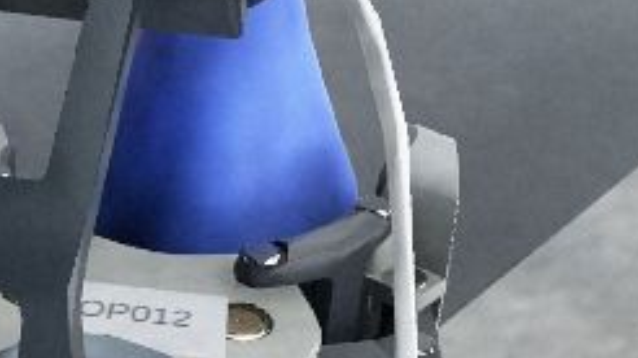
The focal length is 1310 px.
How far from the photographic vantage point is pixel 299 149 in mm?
296

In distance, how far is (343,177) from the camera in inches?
12.32

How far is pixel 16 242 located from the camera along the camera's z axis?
0.175m

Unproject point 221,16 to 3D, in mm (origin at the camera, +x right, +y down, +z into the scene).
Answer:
(-15, -24, 198)

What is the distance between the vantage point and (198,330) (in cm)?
23.6

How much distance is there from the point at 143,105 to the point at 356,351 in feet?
0.263

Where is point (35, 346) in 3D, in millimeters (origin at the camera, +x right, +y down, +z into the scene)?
(-38, 23, 175)

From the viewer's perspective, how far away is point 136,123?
0.294m

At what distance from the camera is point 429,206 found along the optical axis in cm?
27.7

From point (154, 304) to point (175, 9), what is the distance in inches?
2.63

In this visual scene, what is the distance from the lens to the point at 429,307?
0.906 ft

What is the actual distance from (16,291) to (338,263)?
0.095 metres

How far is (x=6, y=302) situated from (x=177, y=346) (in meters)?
0.034

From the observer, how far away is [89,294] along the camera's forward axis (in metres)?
0.242

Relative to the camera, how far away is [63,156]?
178mm

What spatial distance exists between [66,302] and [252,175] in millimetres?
119

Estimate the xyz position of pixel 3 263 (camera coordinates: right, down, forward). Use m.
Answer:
(-0.043, 0.011, 0.174)

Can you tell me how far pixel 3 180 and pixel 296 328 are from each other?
0.260ft
